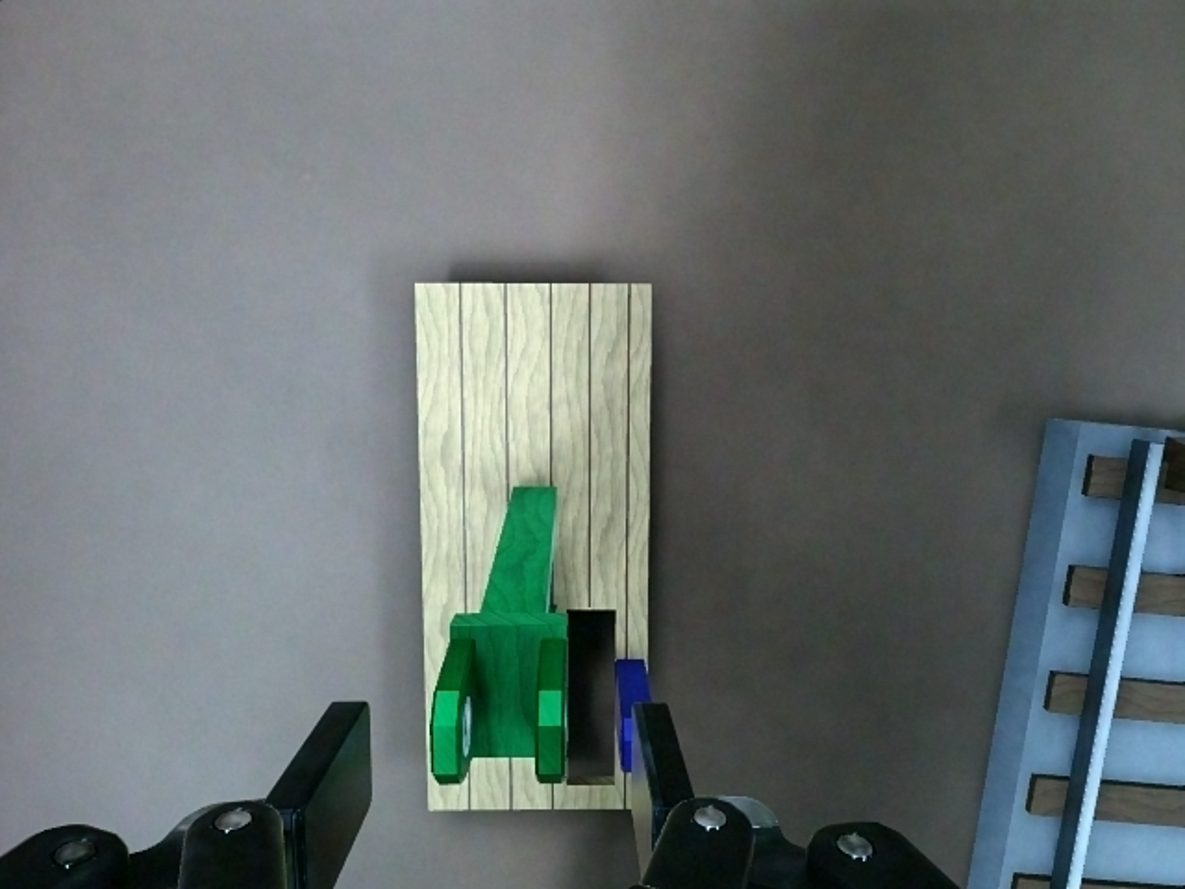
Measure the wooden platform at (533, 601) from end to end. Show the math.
Physical span ~ 19.9 cm
Edges: (533, 283), (533, 809)
Span in the image = 809 - 283 = 526 px
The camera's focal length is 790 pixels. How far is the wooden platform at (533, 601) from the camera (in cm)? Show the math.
Depth = focal length * physical span / span in the image = 790 * 19.9 / 526 = 29.9 cm
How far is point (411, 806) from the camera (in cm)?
33.2
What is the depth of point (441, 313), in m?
0.282
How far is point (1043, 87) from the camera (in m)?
0.300
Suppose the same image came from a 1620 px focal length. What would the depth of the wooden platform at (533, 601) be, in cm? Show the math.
Depth = focal length * physical span / span in the image = 1620 * 19.9 / 526 = 61.3 cm
